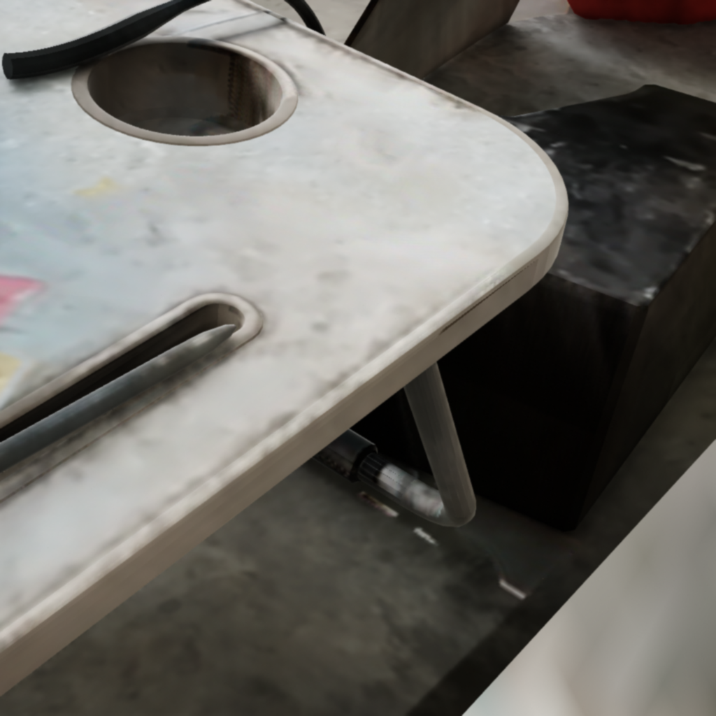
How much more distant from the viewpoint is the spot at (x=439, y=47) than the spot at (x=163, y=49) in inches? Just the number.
19.8
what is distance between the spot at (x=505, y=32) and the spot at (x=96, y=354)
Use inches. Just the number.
32.6
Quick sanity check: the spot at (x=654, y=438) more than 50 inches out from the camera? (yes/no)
no
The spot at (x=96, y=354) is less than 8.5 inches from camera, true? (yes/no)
no
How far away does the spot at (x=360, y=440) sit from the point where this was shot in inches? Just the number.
26.8
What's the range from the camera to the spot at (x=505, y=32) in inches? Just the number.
44.2
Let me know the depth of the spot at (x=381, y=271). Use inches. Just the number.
16.0
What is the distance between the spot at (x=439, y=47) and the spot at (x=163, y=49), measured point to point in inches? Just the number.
21.0
